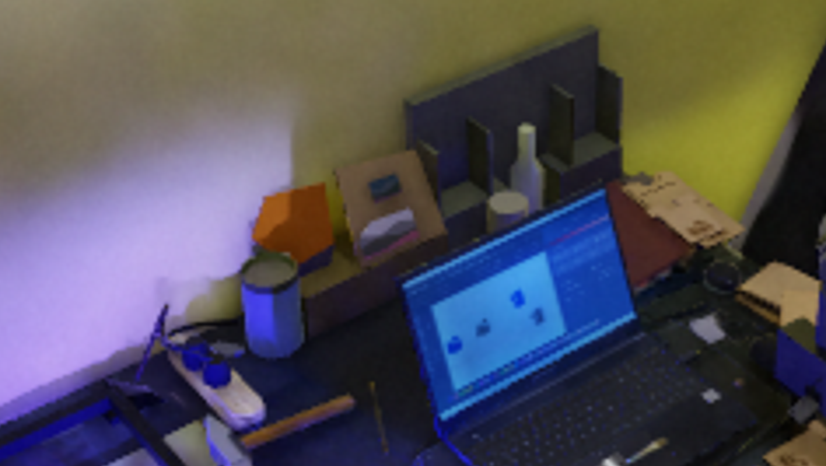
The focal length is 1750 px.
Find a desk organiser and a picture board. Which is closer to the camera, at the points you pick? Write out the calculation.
Desk organiser: pixel (582, 138), depth ≈ 287.1 cm
Picture board: pixel (386, 229), depth ≈ 258.1 cm
Compare the depths: 258.1 < 287.1
Closer to the camera: picture board
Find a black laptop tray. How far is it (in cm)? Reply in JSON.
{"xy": [768, 404], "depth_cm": 240.4}
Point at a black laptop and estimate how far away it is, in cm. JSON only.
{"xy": [495, 313], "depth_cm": 237.5}
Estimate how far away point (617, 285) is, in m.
2.499
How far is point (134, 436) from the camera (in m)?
2.349
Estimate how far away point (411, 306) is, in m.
2.296
